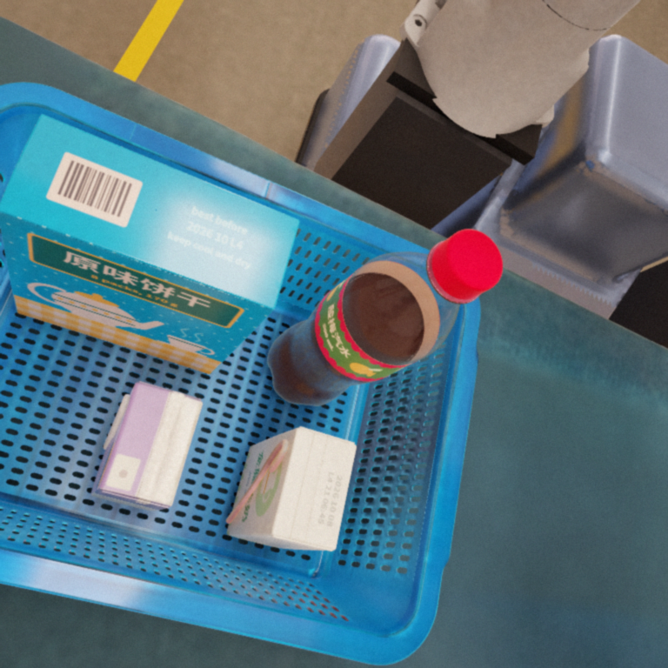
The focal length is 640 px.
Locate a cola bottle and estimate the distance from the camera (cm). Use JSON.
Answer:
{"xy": [396, 298], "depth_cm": 32.2}

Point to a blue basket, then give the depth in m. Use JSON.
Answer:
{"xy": [390, 597], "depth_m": 0.404}

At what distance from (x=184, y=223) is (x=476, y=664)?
407mm

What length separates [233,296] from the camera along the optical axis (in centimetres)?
32.9

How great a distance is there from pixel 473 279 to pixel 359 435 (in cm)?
24.1

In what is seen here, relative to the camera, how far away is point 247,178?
417mm

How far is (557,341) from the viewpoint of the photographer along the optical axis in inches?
24.54

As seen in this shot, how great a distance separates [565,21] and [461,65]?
4.08 inches

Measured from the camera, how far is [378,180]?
754mm

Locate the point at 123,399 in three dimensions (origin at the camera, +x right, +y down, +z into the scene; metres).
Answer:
(-0.122, 0.038, 0.372)

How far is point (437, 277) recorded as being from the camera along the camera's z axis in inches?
11.71

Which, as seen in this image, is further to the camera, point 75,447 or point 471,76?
point 471,76

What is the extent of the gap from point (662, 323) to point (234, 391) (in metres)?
0.672

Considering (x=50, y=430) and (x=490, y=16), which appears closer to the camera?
(x=50, y=430)

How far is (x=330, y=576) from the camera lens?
0.461 m

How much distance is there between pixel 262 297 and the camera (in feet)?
1.093

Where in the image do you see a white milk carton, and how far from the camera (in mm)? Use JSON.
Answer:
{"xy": [296, 485], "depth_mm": 370}

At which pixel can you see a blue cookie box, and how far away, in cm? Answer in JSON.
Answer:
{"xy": [84, 247], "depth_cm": 31.2}

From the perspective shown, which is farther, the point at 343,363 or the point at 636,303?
the point at 636,303

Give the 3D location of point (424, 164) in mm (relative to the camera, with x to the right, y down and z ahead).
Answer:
(99, -186, 705)

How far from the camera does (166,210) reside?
1.061ft
